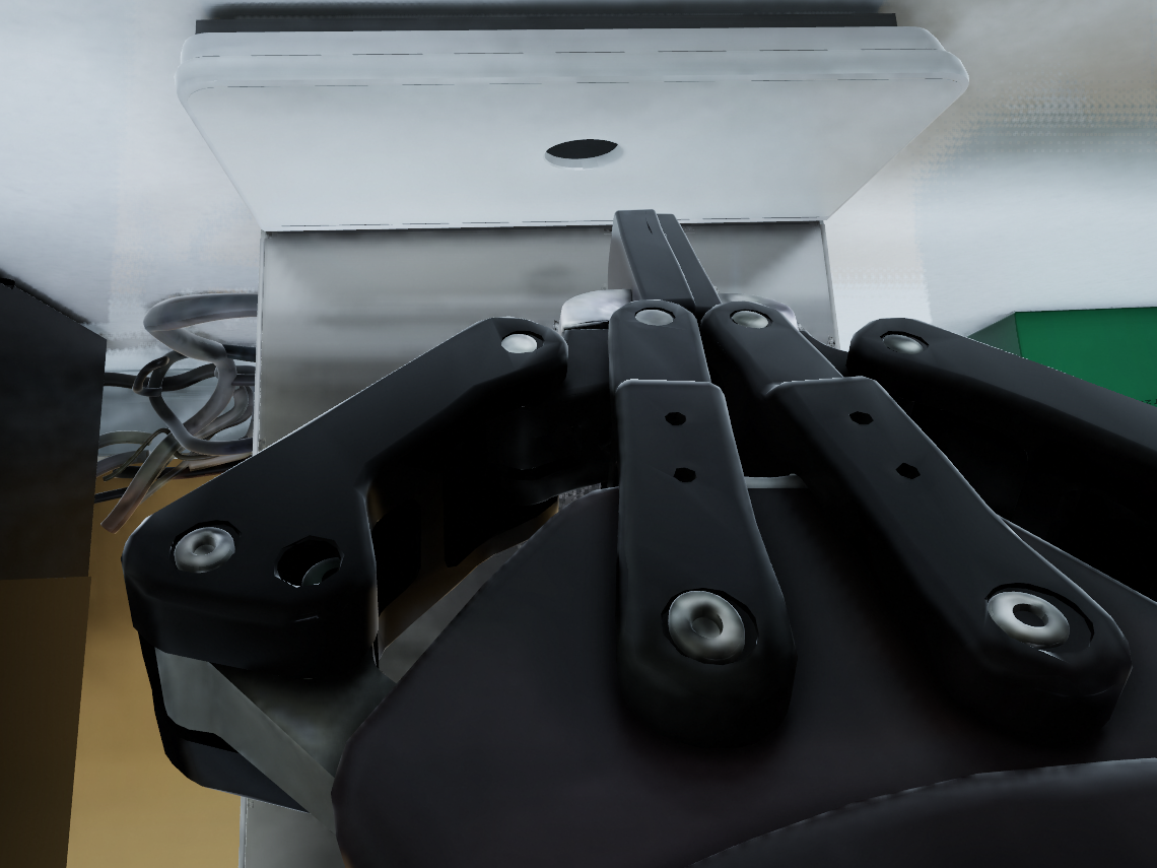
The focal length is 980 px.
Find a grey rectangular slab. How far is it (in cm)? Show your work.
Pixel: (268, 155)
Edges: (220, 157), (900, 149)
Size in pixels = √((900 - 220)² + (157 - 149)²) = 680 px
True size ≈ 17.3 cm
Depth = focal length × true size / size in pixels = 980 × 17.3 / 680 = 24.9 cm
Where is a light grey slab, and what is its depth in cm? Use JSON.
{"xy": [654, 48], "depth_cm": 21.4}
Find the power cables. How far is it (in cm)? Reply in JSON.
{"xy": [247, 444], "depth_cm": 49.9}
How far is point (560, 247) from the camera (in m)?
0.305
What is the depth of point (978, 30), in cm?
24.6
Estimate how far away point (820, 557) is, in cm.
9.0
